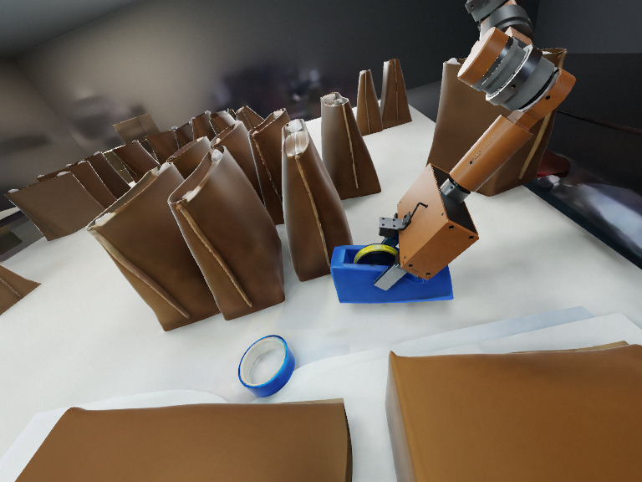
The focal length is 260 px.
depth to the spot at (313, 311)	52.6 cm
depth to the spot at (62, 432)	26.3 cm
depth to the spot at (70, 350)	63.7 cm
